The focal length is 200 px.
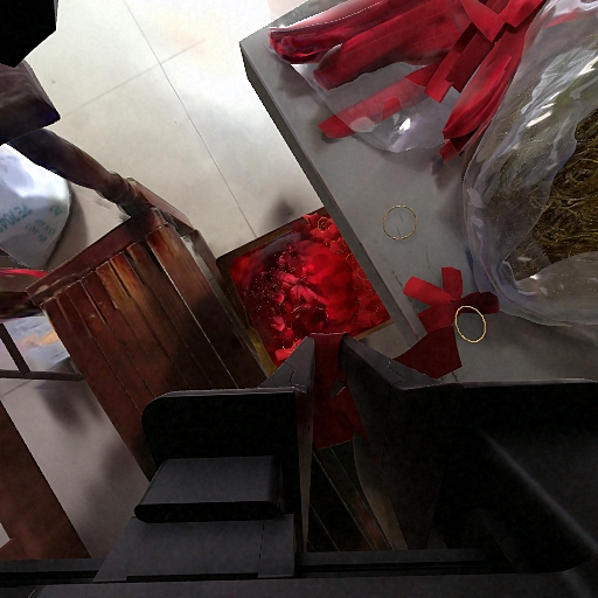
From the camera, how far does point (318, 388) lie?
106 millimetres

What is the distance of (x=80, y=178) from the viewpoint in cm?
31.1

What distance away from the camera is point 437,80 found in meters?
0.163

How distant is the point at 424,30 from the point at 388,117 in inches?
2.57

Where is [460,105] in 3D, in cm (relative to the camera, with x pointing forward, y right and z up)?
(14.2, 11.7, 13.9)

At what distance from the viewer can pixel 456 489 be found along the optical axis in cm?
4.2

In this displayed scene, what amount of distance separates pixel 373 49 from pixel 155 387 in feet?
2.027

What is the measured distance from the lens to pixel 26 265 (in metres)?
0.729

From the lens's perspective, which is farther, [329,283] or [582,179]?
[329,283]

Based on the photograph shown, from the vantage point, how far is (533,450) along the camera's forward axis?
32 mm

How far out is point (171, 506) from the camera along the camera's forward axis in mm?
33

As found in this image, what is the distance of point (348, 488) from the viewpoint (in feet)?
1.910

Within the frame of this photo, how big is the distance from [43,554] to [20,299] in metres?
0.472

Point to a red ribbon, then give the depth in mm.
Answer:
[466, 67], 157 mm

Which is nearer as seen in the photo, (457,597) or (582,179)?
(457,597)

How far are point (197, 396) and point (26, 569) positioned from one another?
1.56 inches

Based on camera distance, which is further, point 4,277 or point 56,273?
point 4,277

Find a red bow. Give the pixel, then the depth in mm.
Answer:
(432, 296), 168 mm

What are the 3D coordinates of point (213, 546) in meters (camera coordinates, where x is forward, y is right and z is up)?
(0.031, -0.013, -0.039)
